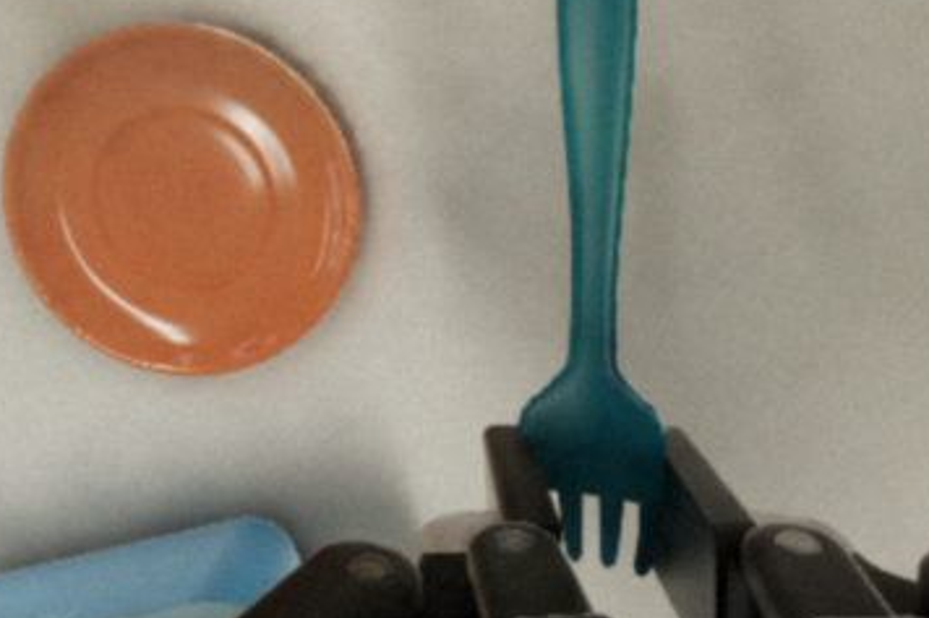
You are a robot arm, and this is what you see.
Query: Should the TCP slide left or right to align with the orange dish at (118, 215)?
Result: left
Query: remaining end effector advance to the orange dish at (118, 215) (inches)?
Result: approx. 4.0 inches
